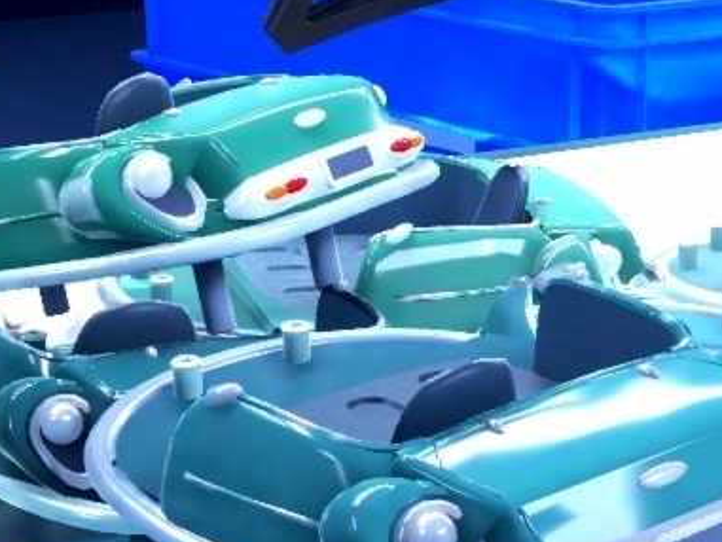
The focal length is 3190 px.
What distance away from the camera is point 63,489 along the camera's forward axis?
0.868 m

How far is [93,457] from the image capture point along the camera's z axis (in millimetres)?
814

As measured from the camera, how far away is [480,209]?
112.0 centimetres

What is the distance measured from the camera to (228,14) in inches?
96.62

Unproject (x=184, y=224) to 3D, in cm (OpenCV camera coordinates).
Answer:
(-5.0, -1.3, 91.2)

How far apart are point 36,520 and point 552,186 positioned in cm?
26.1

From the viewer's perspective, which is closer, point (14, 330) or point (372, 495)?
point (372, 495)

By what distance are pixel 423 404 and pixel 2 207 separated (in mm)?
236

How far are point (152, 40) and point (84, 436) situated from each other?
1684 millimetres

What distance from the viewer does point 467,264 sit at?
3.492 feet

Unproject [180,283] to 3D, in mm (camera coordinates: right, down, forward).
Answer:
(-63, 4, 1116)

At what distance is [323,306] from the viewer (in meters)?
0.981

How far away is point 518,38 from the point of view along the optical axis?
2.168 metres

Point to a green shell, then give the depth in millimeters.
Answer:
[199, 141], 916 millimeters

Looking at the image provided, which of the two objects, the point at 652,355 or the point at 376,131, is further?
the point at 376,131

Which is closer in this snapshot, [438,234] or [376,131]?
[376,131]

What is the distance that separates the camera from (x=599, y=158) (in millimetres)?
1543

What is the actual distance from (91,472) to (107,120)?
161 millimetres
